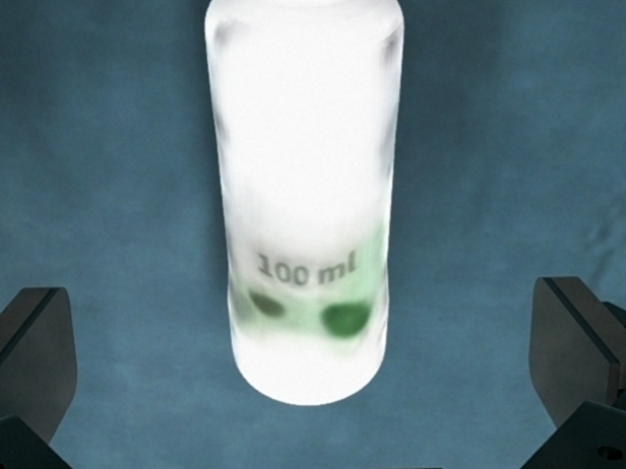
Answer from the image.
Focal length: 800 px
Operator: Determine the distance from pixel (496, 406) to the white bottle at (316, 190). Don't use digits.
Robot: one hundred thirty millimetres
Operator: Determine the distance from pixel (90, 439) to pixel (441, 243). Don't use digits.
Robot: one hundred thirty-two millimetres
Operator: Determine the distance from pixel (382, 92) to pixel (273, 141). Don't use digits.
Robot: twenty-two millimetres
